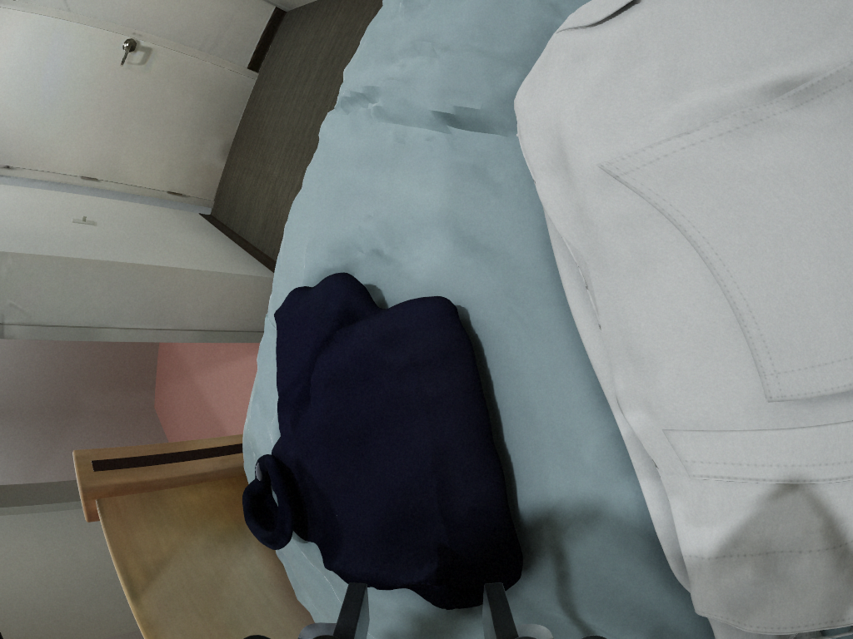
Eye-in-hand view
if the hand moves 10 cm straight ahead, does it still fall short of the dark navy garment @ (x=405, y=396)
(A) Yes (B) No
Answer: (B) No
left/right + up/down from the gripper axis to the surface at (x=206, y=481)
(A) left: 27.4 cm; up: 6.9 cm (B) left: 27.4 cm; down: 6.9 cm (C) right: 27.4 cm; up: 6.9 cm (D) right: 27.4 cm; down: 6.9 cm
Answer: (B) left: 27.4 cm; down: 6.9 cm
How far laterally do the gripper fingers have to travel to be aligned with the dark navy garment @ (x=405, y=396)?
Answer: Left: 1.1 cm.
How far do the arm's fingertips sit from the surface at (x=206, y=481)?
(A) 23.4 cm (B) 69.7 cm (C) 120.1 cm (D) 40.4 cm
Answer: (D) 40.4 cm
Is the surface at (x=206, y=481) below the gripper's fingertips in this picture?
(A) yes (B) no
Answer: (B) no
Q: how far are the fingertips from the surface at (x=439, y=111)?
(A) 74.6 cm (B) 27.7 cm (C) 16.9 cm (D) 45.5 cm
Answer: (B) 27.7 cm
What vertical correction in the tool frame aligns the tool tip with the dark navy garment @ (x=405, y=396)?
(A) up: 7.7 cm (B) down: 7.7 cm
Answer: (A) up: 7.7 cm
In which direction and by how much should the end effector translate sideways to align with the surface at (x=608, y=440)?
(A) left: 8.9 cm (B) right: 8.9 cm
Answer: (B) right: 8.9 cm
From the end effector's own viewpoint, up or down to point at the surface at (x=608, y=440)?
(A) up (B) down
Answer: (A) up
